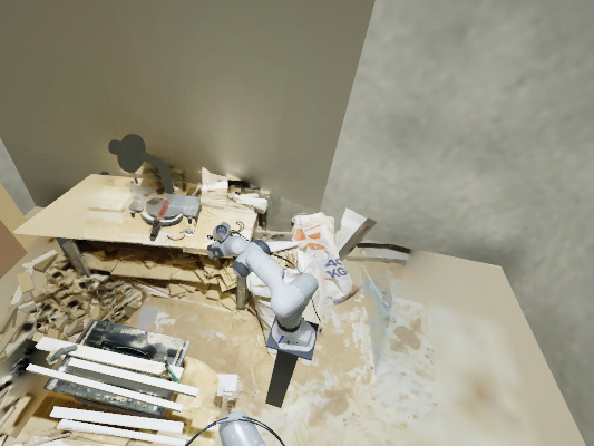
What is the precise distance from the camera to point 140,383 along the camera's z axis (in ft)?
4.33

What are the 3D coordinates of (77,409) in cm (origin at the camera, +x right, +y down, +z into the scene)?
(-100.6, 85.5, 140.3)

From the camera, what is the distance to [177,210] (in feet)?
7.33

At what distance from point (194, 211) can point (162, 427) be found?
132.5 cm

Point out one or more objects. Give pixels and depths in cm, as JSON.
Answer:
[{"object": "orange printed sack", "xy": [314, 229], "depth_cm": 264.0}, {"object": "white wooden strip", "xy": [179, 443], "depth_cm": 135.4}, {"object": "long white board", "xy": [106, 357], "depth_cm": 137.0}]

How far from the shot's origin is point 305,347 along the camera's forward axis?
5.128 ft

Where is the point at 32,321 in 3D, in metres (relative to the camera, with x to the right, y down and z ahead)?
(-1.698, 0.634, 1.959)

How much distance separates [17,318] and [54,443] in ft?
3.45

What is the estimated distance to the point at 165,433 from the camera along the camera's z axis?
4.606ft

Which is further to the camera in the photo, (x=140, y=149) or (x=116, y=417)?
(x=140, y=149)

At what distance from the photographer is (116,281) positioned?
8.447ft

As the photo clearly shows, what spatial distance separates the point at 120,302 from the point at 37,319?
525 mm

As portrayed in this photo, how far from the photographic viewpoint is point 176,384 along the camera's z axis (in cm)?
133.1

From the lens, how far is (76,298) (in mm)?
2237

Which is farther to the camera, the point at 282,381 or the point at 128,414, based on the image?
the point at 282,381

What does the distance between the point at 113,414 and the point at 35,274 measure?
136.0 centimetres

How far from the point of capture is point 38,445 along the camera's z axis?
129.5 cm

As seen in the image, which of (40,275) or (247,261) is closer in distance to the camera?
(247,261)
